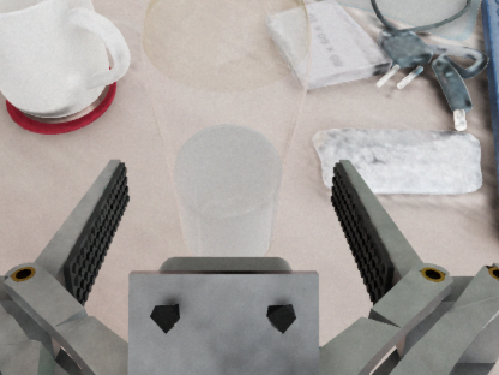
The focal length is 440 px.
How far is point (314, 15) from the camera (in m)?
0.41
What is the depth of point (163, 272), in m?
0.06
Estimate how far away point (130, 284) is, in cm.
6.3
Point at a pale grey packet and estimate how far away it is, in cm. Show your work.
Location: (392, 154)
Opposite edges: (320, 159), (479, 163)
Size in pixels = sqrt((479 - 320)^2 + (163 - 159)^2) = 159 px
Actual size ≈ 11.3 cm
Depth = focal length * actual size / size in pixels = 440 * 11.3 / 159 = 31.3 cm
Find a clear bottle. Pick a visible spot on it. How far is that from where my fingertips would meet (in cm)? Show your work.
Where the fingertips would meet: at (230, 166), depth ≈ 21.8 cm
Clear bottle: at (234, 84), depth ≈ 13.4 cm
Ahead = object depth - fingertip depth = 13.4 - 21.8 = -8.4 cm
Right of the fingertips ≈ 0.2 cm
Down from the fingertips ≈ -3.0 cm
Straight-line distance = sqrt(ahead^2 + right^2 + down^2) = sqrt((-8.4)^2 + 0.2^2 + (-3.0)^2) = 8.9 cm
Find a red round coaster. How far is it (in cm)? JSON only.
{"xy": [79, 123], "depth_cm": 34.3}
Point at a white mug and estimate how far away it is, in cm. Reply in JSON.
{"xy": [60, 45], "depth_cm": 28.1}
